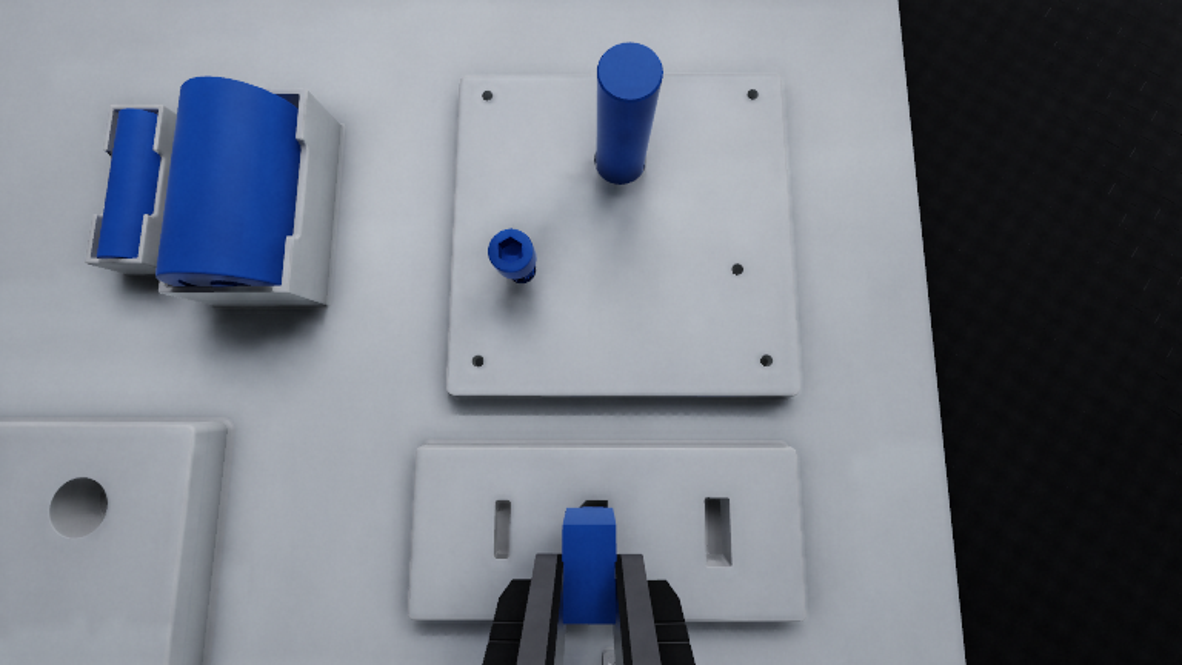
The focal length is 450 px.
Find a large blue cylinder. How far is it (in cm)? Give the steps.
Pixel: (216, 147)
Opposite edges: (220, 285), (247, 83)
Size in the image = √((247 − 220)² + (285 − 83)²) = 204 px
True size ≈ 5.9 cm
Distance from the camera = focal length × true size ÷ size in the image = 450 × 5.9 ÷ 204 = 13.0 cm
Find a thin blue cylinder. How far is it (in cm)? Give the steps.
Pixel: (130, 207)
Opposite edges: (121, 258), (143, 111)
Size in the image = √((143 − 121)² + (258 − 111)²) = 149 px
True size ≈ 5.0 cm
Distance from the camera = focal length × true size ÷ size in the image = 450 × 5.0 ÷ 149 = 15.1 cm
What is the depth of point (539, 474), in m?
0.135
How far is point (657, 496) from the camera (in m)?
0.134
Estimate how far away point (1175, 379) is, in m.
0.152
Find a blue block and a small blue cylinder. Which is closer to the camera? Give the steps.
Blue block: at (599, 601), depth ≈ 9.9 cm
Small blue cylinder: at (508, 248), depth ≈ 12.9 cm
Depths: 9.9 < 12.9
Answer: blue block
